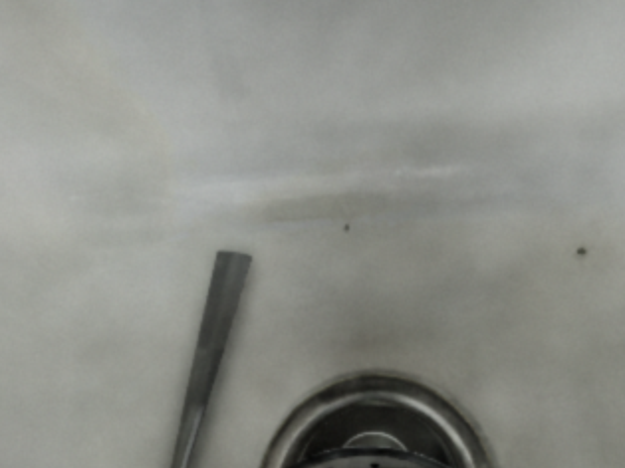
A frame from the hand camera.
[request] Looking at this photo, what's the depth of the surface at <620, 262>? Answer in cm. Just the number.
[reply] 21
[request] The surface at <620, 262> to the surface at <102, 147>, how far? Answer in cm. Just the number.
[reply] 27
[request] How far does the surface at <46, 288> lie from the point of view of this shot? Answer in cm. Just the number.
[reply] 23
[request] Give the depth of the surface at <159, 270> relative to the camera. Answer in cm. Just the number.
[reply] 23
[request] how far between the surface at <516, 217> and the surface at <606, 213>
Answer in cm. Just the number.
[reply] 5
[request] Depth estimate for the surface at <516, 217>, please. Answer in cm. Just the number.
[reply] 22
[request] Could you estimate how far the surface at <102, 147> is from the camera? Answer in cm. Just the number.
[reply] 22
